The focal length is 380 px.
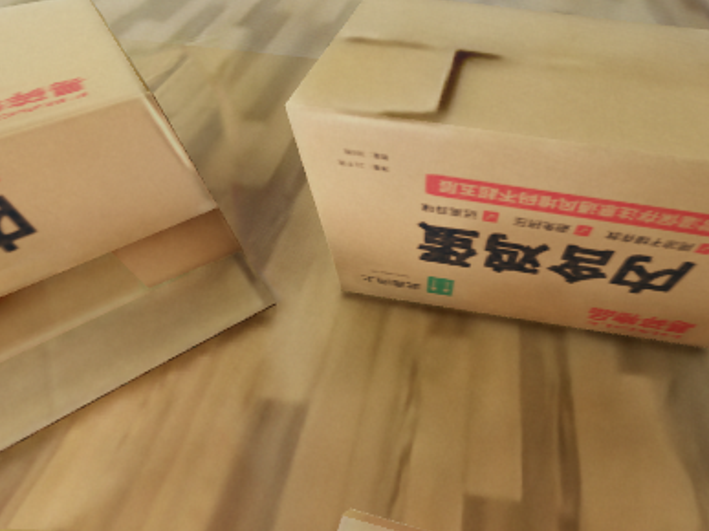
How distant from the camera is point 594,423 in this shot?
0.482 m

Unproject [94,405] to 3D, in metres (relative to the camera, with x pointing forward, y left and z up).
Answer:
(0.626, 0.334, -0.190)

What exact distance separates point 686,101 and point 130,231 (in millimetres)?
673

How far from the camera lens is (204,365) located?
2.083 ft

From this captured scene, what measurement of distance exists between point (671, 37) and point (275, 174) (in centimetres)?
73.4

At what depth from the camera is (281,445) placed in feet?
1.795

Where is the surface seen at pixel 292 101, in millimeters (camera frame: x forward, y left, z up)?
(398, 51, 163)

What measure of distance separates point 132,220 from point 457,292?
44.2 cm

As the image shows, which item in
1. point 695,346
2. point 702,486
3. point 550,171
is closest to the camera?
point 550,171

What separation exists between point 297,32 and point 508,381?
123.6cm

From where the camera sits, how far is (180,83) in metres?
1.129

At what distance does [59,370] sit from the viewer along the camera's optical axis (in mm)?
646

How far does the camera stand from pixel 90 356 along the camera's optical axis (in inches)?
25.67

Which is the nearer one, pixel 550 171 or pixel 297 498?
pixel 550 171

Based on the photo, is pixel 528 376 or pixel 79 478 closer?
pixel 528 376

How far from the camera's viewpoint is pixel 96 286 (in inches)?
29.17

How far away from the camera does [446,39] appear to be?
43.4cm
